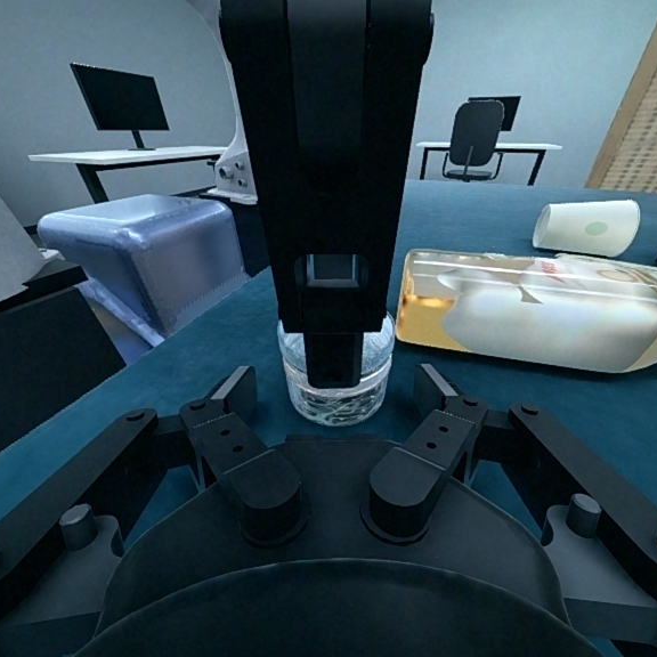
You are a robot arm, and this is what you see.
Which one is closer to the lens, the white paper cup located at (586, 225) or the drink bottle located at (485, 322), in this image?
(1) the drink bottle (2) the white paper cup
1
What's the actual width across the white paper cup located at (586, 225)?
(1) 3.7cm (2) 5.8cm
2
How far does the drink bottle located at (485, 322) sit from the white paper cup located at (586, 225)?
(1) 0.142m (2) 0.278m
2
